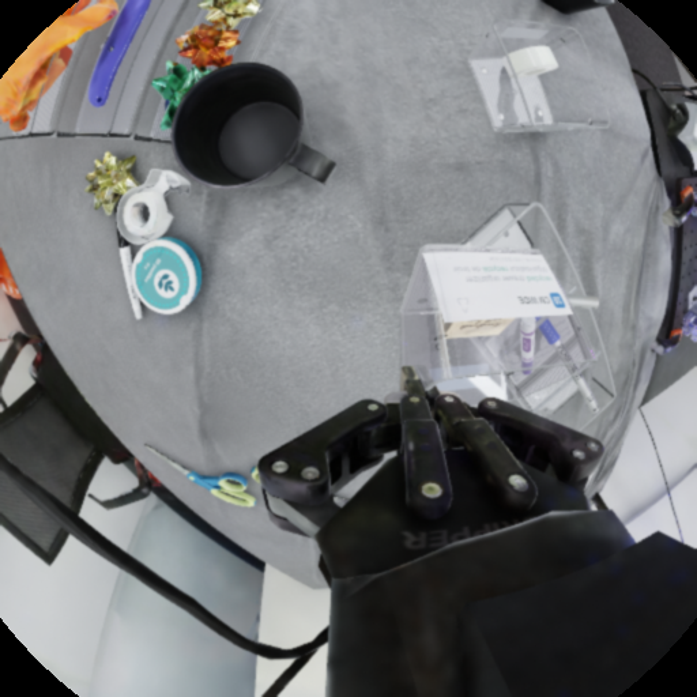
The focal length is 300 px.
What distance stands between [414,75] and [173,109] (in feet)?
0.710

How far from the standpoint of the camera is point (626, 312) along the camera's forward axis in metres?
0.316

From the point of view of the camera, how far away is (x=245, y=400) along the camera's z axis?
357 mm

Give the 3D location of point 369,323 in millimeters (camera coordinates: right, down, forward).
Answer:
(22, -26, 313)

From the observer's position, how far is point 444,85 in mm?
195

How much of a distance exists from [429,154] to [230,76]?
0.181 metres

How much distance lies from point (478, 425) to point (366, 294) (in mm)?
218

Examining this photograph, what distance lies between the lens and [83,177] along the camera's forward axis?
20.7 cm

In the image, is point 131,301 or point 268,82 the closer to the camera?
point 268,82

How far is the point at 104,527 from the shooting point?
1.033 meters

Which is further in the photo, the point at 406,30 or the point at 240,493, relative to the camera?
the point at 240,493

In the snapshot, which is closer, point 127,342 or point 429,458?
point 429,458

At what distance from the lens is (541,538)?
1.30 inches

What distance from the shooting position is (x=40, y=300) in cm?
26.8

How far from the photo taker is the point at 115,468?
4.222 feet

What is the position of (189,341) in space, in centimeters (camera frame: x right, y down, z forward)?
(-18.1, -0.9, 31.4)

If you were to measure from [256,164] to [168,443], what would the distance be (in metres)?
0.405
